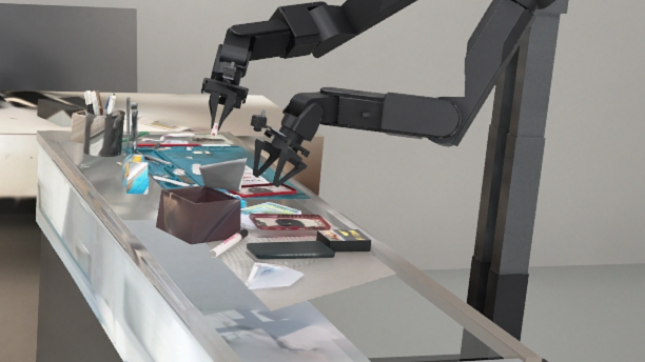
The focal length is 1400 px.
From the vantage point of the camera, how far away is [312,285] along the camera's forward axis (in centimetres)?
241.9

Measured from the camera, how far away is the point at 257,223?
271.8cm

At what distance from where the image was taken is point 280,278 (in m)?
2.41

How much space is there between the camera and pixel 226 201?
2.62 meters

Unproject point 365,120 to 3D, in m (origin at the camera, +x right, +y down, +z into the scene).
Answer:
(0.092, -0.130, 3.002)

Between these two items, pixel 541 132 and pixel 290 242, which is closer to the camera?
pixel 290 242

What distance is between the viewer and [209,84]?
3.08 metres

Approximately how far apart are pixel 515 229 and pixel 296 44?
0.67 metres

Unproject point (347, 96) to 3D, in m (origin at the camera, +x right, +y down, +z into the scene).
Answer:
(0.053, -0.183, 3.007)

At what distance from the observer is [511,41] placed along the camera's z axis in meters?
2.93

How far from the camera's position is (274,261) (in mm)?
2535

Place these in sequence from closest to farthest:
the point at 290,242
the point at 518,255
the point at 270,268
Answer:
the point at 270,268 < the point at 290,242 < the point at 518,255

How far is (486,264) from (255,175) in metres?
0.66

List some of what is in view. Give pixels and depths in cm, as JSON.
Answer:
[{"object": "brown box", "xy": [194, 218], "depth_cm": 258.3}, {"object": "black capped marker", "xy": [220, 247], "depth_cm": 253.7}, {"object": "white packet", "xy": [282, 276], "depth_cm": 242.5}, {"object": "dark grey pen cup", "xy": [103, 129], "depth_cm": 317.9}, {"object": "dark grey cigarette pack", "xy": [336, 243], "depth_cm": 261.4}, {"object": "black phone", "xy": [273, 248], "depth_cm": 257.3}]

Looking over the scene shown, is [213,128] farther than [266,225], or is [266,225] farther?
[213,128]

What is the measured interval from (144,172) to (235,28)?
1.488ft

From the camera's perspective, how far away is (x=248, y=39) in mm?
3162

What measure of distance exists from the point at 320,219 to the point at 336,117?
0.32 meters
